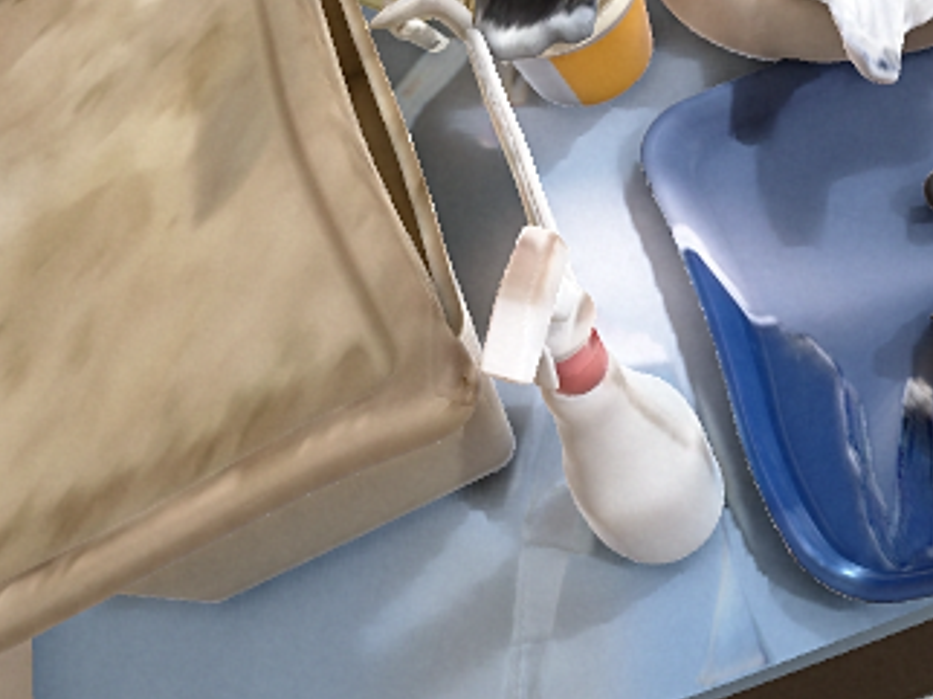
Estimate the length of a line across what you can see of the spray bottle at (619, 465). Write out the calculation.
True size ≈ 6.7 cm
Endpoints: (570, 490), (701, 424)
Size in the image = √((701 - 570)² + (490 - 424)²) = 147 px
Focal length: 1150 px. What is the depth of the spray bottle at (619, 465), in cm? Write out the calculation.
Distance from the camera = focal length × true size / size in the image = 1150 × 6.7 / 147 = 52.4 cm
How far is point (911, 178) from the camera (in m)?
0.63
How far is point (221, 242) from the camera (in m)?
0.53
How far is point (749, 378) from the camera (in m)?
0.58
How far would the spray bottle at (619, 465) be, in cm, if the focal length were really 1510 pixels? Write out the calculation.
Distance from the camera = focal length × true size / size in the image = 1510 × 6.7 / 147 = 68.8 cm
